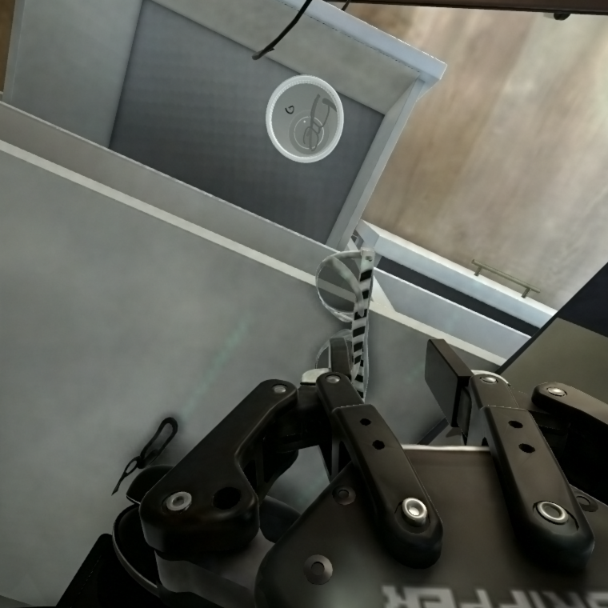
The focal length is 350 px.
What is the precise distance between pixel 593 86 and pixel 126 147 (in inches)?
37.62

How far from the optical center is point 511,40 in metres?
0.709

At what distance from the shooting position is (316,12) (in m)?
0.390

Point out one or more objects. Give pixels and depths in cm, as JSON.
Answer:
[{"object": "plastic lid", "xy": [301, 130], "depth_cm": 54.2}, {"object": "eyeglasses", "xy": [349, 279], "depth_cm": 22.9}]

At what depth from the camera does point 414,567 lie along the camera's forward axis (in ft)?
0.206

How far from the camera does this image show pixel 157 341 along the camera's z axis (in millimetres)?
275

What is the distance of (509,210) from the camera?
81.4 cm

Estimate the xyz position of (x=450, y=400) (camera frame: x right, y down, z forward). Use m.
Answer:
(0.055, 0.036, 0.133)

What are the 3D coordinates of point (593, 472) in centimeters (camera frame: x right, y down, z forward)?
(8.8, 5.1, 10.8)

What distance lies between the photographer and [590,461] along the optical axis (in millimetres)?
108

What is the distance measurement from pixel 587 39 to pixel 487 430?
3.208ft

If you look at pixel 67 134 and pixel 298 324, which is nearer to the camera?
pixel 298 324

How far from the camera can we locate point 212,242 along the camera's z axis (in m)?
0.248

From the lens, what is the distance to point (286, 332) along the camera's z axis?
26.8 centimetres

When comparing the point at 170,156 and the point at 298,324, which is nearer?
the point at 298,324

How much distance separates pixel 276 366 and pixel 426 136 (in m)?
0.707

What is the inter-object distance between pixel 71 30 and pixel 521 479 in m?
0.711

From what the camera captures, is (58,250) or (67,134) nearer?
(58,250)
